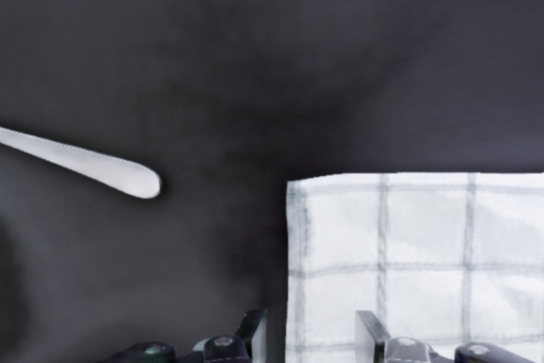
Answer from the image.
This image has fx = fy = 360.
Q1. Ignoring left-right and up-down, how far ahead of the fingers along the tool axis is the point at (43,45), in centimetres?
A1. 1.1

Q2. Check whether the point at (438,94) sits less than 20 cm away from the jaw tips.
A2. yes

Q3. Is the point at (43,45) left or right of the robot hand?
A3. left

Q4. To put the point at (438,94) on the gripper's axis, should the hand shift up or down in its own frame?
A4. up

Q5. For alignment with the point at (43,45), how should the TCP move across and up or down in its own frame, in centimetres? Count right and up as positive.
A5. -11.4, 12.1

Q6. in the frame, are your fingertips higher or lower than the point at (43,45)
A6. lower

